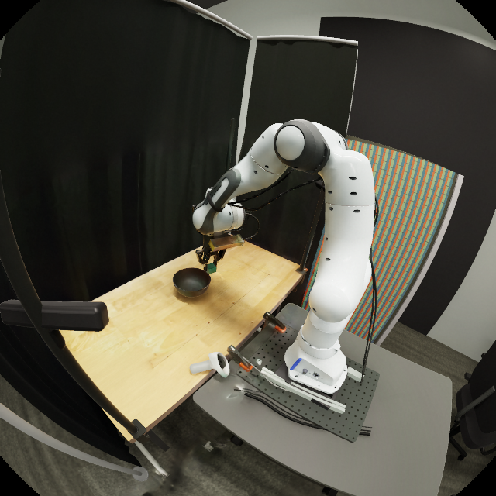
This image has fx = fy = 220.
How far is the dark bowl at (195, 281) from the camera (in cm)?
98.7
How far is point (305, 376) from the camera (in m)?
0.594
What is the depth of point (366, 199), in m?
0.383
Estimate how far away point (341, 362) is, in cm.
57.5
